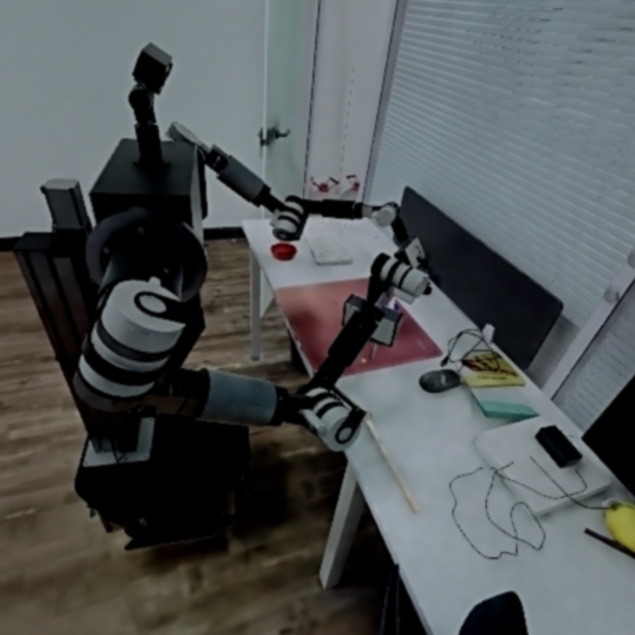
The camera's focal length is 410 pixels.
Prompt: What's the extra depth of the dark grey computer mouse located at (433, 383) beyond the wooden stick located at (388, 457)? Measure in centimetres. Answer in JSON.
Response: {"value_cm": 17.0}

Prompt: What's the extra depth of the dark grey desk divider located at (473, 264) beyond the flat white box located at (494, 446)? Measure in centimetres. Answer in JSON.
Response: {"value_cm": 37.5}

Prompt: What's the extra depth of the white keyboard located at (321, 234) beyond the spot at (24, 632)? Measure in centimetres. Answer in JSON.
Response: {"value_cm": 53.0}

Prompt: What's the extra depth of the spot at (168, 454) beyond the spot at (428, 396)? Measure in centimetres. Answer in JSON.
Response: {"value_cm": 27.0}

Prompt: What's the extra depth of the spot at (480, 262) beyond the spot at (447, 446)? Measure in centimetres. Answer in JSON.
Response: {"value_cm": 32.0}

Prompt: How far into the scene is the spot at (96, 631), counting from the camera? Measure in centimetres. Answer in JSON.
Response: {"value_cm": 117.5}

